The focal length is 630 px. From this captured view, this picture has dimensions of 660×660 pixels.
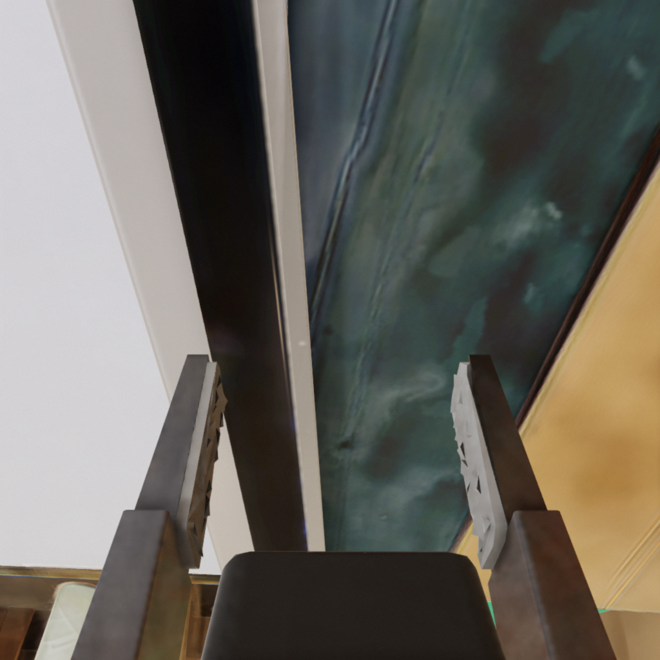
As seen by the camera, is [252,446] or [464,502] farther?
[464,502]

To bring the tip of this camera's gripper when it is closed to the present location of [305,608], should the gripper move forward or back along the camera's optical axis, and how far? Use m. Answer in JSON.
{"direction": "back", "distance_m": 0.086}

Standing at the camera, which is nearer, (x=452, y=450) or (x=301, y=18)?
(x=301, y=18)

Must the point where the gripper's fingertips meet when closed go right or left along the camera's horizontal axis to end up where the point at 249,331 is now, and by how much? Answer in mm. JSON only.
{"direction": "left", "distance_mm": 28}

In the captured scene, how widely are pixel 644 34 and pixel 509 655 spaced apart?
5.89 inches

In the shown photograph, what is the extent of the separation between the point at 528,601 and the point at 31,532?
29.9 centimetres

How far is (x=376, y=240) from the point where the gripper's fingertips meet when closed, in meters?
0.079

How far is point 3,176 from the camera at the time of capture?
0.186 meters

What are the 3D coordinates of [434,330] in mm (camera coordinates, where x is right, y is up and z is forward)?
(38, 0, 230)

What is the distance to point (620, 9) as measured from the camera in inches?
6.17

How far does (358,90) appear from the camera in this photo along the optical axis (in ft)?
0.561

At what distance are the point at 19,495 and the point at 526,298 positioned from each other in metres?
0.246

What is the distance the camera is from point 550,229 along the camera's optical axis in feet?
0.657

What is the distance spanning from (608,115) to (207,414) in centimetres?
13.7

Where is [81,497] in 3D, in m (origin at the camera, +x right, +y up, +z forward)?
(-0.118, -0.079, 0.300)

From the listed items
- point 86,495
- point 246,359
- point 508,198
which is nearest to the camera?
point 508,198

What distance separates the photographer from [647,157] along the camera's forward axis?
0.596ft

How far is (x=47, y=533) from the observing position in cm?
32.3

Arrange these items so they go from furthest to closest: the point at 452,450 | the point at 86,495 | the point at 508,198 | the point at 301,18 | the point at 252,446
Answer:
the point at 86,495 → the point at 452,450 → the point at 252,446 → the point at 508,198 → the point at 301,18

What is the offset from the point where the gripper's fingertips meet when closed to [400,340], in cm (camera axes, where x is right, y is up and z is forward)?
(2.4, 0.8, 9.7)

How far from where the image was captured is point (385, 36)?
0.530ft

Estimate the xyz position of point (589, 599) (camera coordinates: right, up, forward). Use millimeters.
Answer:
(37, -38, 89)

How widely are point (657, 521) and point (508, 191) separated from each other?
207mm

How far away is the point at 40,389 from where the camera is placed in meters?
0.249

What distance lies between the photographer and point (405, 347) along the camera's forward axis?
0.236 meters

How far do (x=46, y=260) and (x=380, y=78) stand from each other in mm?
121

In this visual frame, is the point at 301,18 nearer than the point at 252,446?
Yes
